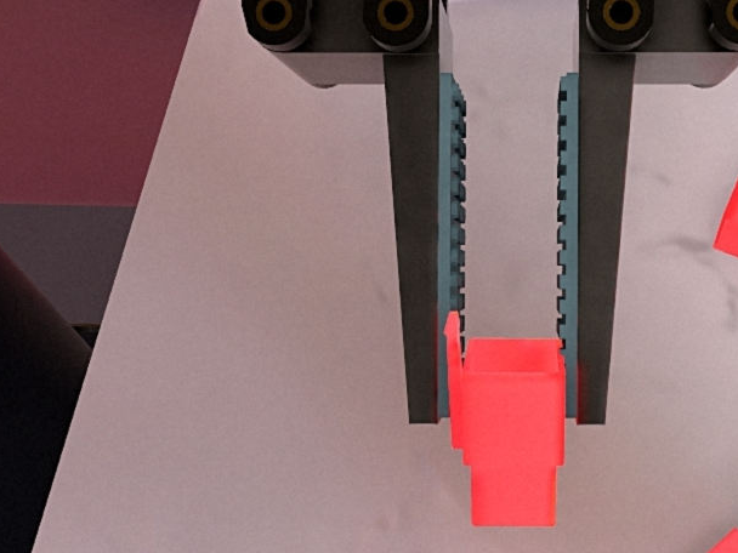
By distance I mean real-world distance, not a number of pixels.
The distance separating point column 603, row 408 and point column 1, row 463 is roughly 25.2 centimeters.
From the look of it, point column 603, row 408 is 14.8 centimeters from the camera.
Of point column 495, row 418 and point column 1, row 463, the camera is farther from point column 1, row 463.
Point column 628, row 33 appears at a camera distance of 14.1 centimeters.
